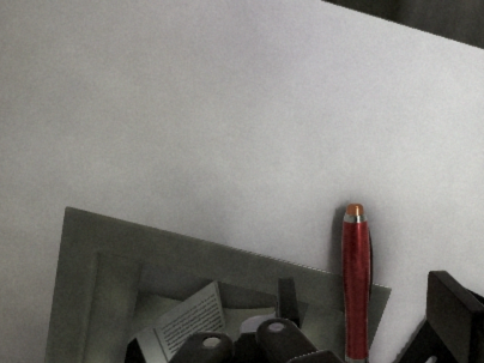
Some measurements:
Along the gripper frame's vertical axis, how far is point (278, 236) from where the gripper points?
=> 0.013 m up
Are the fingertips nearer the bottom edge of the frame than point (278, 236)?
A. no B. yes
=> B. yes
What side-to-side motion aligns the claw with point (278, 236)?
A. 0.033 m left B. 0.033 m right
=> A. 0.033 m left
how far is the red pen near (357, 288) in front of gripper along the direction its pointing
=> 0.022 m
